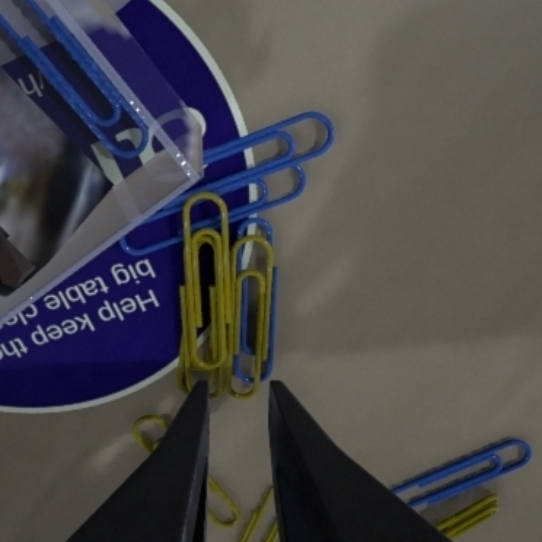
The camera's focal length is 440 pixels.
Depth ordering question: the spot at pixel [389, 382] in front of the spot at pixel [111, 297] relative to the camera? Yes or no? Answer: no
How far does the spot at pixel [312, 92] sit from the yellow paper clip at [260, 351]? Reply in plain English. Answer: The straight-line distance between the yellow paper clip at [260, 351] and the spot at pixel [312, 92] is 7.0 cm.
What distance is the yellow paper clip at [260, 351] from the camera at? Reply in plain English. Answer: From where the picture was taken, the yellow paper clip at [260, 351] is about 12.7 cm away.
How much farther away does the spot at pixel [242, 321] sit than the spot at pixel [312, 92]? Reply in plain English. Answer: The extra depth of the spot at pixel [242, 321] over the spot at pixel [312, 92] is 2.5 cm.
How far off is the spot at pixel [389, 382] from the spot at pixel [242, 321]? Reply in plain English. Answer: Going straight from the spot at pixel [242, 321] to the spot at pixel [389, 382] covers 4.8 cm.
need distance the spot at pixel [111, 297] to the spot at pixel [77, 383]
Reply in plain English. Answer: The spot at pixel [77, 383] lies at a distance from the spot at pixel [111, 297] of about 3.0 cm.
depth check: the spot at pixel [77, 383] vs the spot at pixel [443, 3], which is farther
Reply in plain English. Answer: Looking at the spot at pixel [77, 383] and the spot at pixel [443, 3], the one further back is the spot at pixel [77, 383].
